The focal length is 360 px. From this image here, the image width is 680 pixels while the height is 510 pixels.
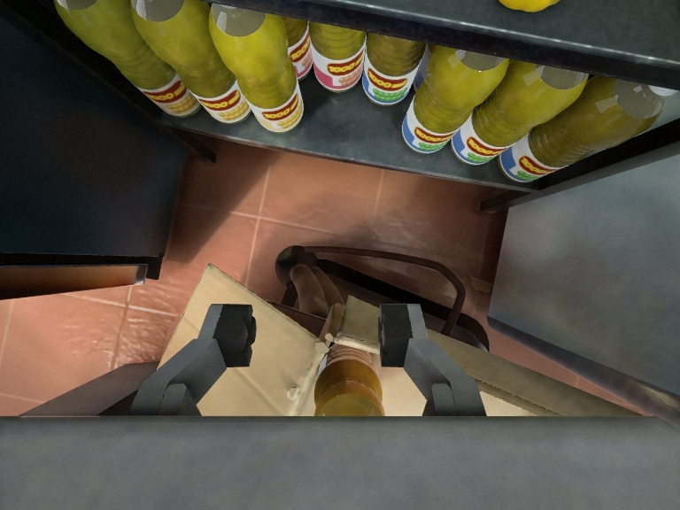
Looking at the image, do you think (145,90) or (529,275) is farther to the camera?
(529,275)

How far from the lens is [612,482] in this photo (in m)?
0.079

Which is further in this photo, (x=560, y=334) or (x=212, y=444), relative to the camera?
(x=560, y=334)

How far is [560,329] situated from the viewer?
1.725 feet

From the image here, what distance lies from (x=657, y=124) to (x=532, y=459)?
51.8 centimetres

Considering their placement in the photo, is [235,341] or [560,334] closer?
[235,341]

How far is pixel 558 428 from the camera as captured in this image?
0.088 meters

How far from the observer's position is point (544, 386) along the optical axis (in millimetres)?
316

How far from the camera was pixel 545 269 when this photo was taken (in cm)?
59.3

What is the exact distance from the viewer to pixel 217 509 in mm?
75

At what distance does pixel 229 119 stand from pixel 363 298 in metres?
0.403

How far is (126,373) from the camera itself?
768 mm

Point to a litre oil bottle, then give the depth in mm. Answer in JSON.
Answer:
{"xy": [255, 47], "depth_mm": 363}

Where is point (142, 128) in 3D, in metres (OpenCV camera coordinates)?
(-0.350, -0.223, 0.633)

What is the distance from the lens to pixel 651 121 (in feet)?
1.170

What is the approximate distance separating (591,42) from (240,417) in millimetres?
301

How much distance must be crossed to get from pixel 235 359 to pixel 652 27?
326 mm

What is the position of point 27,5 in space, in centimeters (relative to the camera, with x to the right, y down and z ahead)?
(-29.7, -23.6, 33.9)
